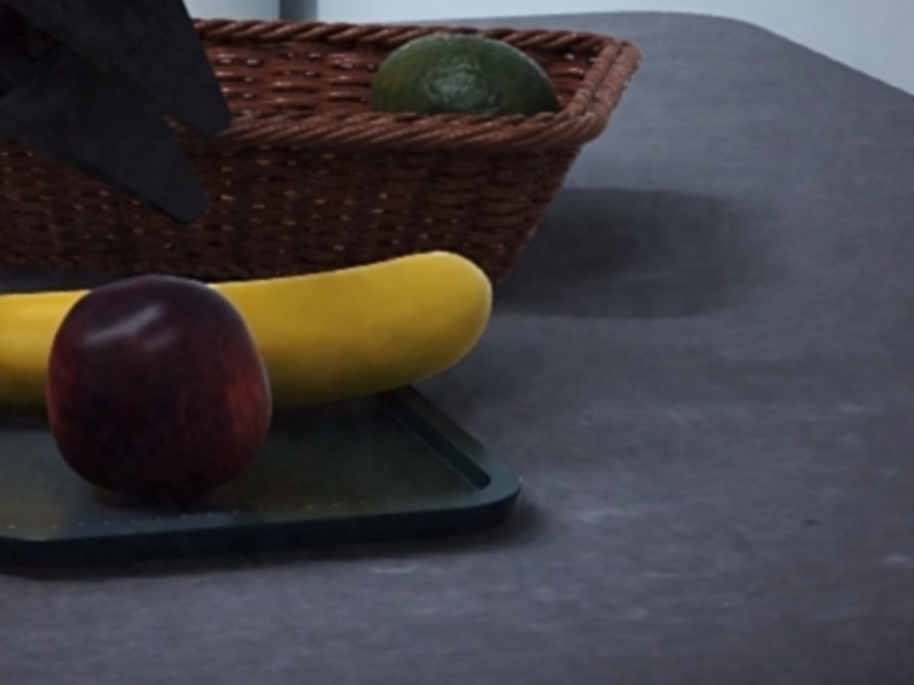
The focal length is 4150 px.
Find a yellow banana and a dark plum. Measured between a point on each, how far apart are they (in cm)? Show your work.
Yellow banana: at (309, 359), depth ≈ 124.8 cm
Dark plum: at (198, 416), depth ≈ 115.2 cm
Offset in the image plane ≈ 3.3 cm
Depth offset = 124.8 - 115.2 = 9.6 cm
Total distance = sqrt(offset in the image plane^2 + depth offset^2) = sqrt(3.3^2 + 9.6^2) = 10.2 cm
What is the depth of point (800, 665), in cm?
106.4
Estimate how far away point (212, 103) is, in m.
1.233
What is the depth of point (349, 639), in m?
1.082
